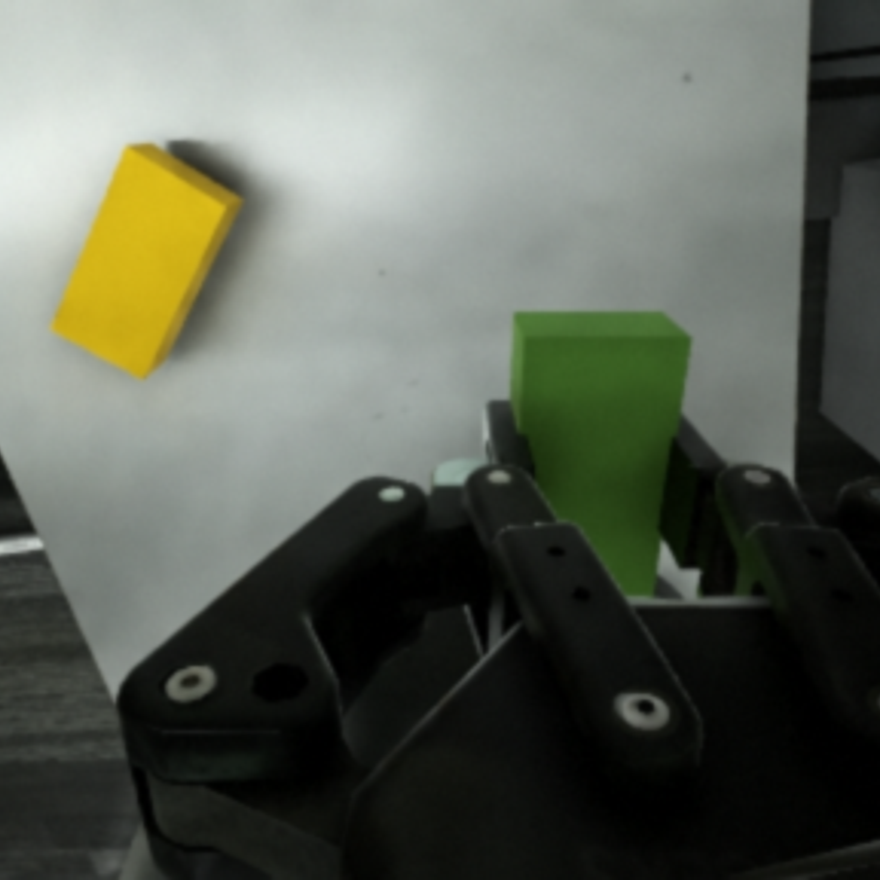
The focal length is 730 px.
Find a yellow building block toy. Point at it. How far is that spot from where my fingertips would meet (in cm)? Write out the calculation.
Where the fingertips would meet: pixel (575, 437), depth ≈ 17.0 cm
Yellow building block toy: pixel (129, 249), depth ≈ 22.0 cm
Ahead = object depth - fingertip depth = 22.0 - 17.0 = 5.0 cm
Right of the fingertips ≈ -12.5 cm
Down from the fingertips ≈ -5.7 cm
Distance = √(ahead² + right² + down²) = √(5.0² + (-12.5)² + (-5.7)²) = 14.6 cm
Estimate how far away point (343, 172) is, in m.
0.233
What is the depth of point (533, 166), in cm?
23.1
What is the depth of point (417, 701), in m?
0.252
